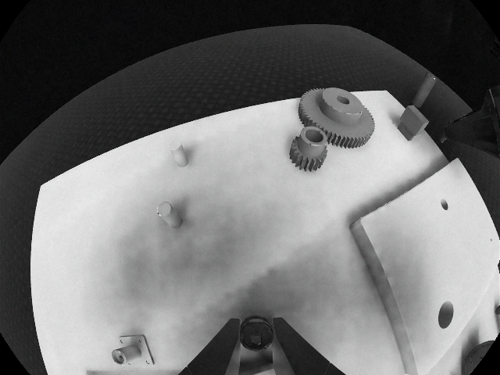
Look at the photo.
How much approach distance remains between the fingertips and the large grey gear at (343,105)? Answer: 58 mm
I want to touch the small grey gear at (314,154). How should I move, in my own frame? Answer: 34 mm to the right, 76 mm up, 42 mm forward
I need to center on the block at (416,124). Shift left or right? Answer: right
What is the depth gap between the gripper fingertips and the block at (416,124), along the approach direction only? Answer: 54 mm
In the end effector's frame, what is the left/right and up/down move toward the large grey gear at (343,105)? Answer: 64 mm to the right, 114 mm up
